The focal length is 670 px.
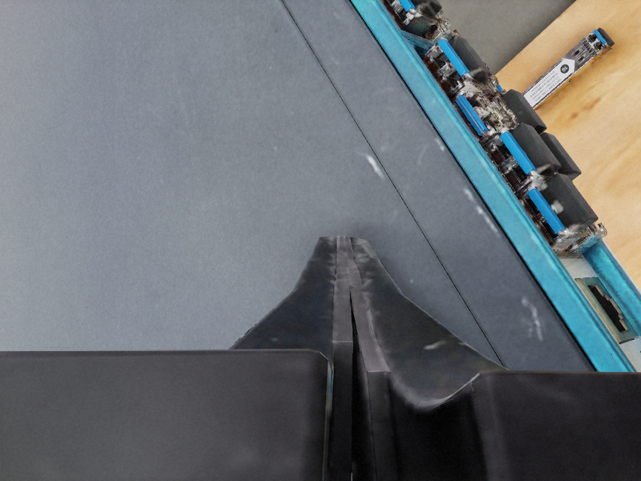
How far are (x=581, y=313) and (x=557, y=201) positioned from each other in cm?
2.7

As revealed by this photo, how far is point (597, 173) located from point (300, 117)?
0.296 metres

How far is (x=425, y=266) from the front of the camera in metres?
0.153

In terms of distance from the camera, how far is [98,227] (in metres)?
0.241

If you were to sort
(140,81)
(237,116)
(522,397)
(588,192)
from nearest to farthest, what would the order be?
(522,397) → (237,116) → (140,81) → (588,192)

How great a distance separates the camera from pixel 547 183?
0.479ft

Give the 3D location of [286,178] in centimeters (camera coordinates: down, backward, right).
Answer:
(-1.7, -18.1, -0.9)

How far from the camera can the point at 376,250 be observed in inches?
6.37

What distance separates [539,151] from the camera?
0.484 feet

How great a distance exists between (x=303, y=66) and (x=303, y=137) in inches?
0.75

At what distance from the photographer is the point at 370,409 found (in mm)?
76

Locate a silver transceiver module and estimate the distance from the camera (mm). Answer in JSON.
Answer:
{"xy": [600, 37], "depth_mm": 399}

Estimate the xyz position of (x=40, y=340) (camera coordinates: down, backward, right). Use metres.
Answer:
(0.040, -0.268, -0.113)

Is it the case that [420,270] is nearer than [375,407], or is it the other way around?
[375,407]

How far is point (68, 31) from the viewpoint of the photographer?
0.257 m

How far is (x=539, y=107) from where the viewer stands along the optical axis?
17.07 inches

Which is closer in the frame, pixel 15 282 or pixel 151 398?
pixel 151 398
